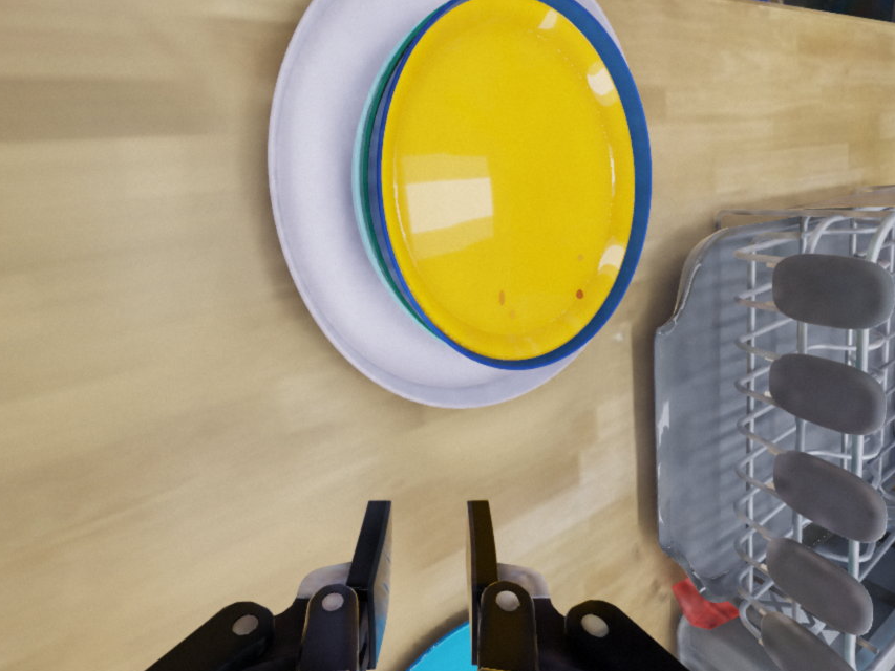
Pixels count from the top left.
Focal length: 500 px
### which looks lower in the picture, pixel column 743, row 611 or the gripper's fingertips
Pixel column 743, row 611.

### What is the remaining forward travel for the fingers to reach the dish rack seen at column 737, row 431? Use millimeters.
242

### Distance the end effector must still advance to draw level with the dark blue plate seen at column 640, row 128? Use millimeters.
155

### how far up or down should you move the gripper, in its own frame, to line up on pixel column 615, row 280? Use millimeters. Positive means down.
-58

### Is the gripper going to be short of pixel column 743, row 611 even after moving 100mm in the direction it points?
Yes.

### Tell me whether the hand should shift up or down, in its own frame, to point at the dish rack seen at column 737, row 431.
down

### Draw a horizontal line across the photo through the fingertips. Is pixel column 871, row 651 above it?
No.

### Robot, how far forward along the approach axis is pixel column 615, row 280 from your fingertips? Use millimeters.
151

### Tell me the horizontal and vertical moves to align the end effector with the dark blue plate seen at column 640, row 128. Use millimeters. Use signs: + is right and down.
(+119, -147)

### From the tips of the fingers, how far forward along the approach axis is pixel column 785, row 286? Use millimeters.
141

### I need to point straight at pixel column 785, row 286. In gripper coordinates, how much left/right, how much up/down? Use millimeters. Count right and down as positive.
(+201, -56)

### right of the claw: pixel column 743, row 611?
Yes.

